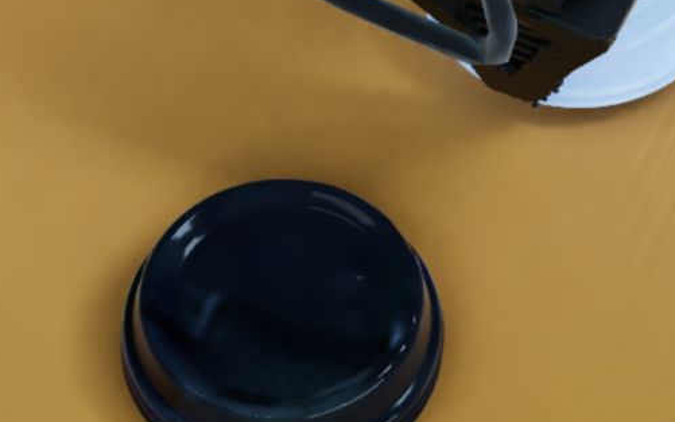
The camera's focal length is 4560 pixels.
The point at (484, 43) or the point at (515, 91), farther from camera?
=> the point at (515, 91)
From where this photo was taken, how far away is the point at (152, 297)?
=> about 114.6 cm
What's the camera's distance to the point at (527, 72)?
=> about 117.0 cm
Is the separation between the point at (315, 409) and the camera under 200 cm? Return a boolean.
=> true
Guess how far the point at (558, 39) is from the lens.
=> about 112.5 cm
